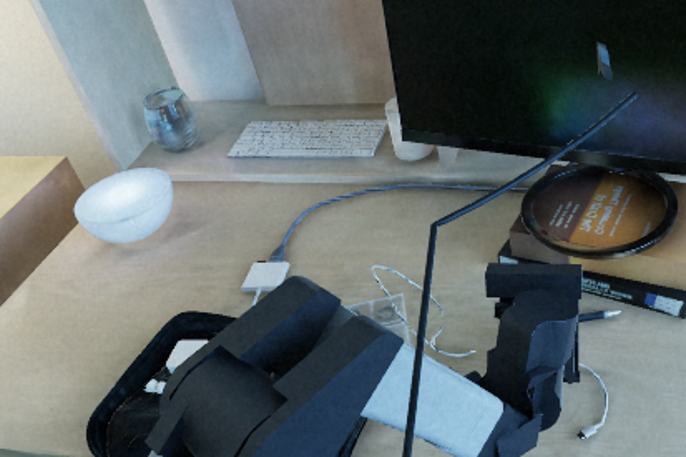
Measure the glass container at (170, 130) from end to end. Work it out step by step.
True span ≈ 12.2 cm
Endpoints: (162, 89), (182, 150)
Apparent span = √((182 - 162)² + (150 - 89)²) = 64 px
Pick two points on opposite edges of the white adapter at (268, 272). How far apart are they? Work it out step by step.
True span ≈ 6.5 cm
Endpoints: (246, 290), (281, 262)
Apparent span = √((281 - 246)² + (290 - 262)²) = 45 px
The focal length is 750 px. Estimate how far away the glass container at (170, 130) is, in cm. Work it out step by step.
Distance = focal length × true span / apparent span = 750 × 12.2 / 64 = 143.0 cm
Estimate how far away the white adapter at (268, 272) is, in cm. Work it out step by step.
Distance = focal length × true span / apparent span = 750 × 6.5 / 45 = 108.3 cm
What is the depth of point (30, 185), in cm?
148.3
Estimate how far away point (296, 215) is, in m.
1.209
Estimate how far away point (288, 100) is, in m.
1.463
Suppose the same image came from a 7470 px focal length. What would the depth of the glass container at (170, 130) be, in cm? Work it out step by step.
Distance = focal length × true span / apparent span = 7470 × 12.2 / 64 = 1424.0 cm
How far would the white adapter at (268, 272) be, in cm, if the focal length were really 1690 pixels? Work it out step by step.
Distance = focal length × true span / apparent span = 1690 × 6.5 / 45 = 244.1 cm
